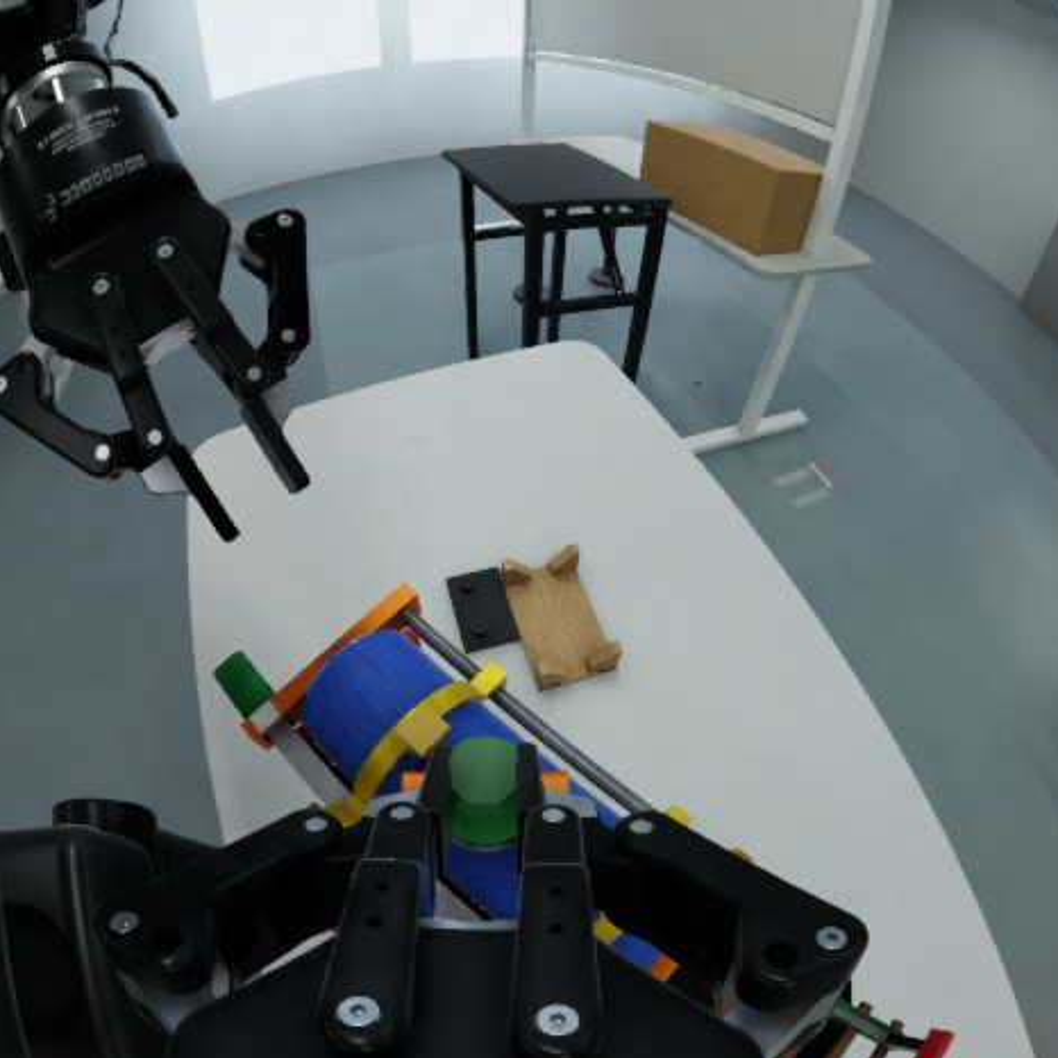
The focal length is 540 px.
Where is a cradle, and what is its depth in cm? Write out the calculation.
Location: (534, 618)
Opposite edges: (463, 642), (592, 605)
Size in pixels = √((592 − 463)² + (642 − 605)²) = 134 px
Real size ≈ 12.3 cm
Distance = focal length × real size ÷ size in pixels = 540 × 12.3 ÷ 134 = 49.6 cm
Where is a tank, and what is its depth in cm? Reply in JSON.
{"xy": [368, 677], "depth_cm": 20.9}
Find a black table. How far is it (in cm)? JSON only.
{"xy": [591, 178], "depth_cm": 113.6}
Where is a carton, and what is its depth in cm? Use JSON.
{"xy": [743, 198], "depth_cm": 102.6}
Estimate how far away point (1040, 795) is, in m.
0.930
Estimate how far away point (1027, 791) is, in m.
0.949
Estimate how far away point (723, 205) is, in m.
1.090
